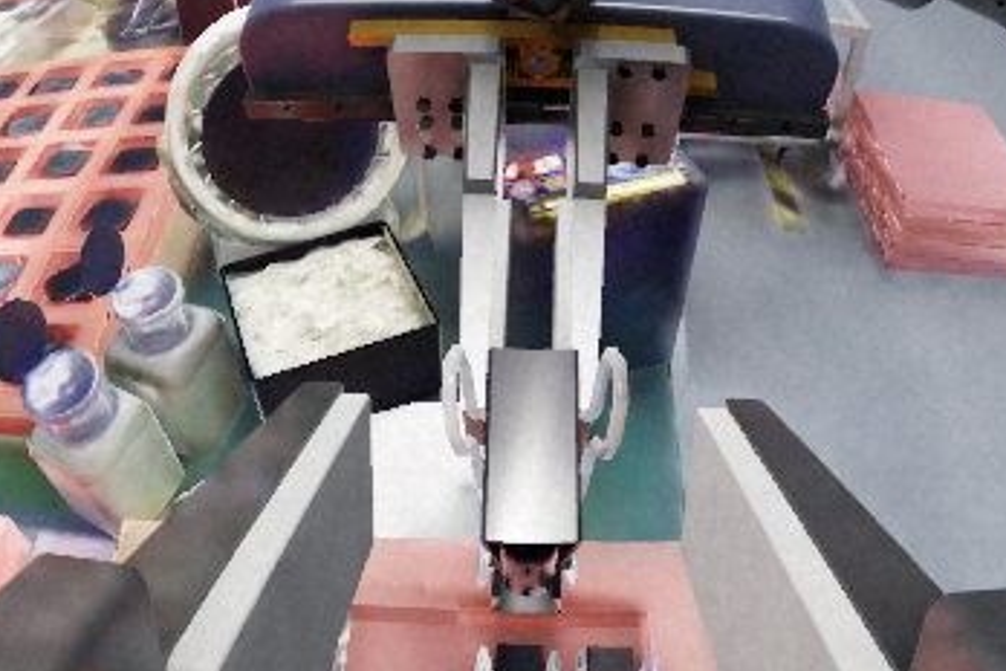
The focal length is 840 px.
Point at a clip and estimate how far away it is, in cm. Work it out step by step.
Pixel: (524, 484)
Edges: (457, 455), (609, 458)
Size in pixels = sqrt((609 - 457)^2 + (458 - 455)^2) = 152 px
Real size ≈ 2.1 cm
Distance = focal length * real size / size in pixels = 840 * 2.1 / 152 = 11.6 cm
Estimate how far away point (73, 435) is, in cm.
34.3
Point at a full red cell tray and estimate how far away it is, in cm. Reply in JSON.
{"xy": [7, 415], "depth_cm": 41.3}
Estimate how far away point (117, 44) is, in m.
0.728
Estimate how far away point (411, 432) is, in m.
0.423
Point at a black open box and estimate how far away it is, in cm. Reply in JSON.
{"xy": [391, 386], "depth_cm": 43.9}
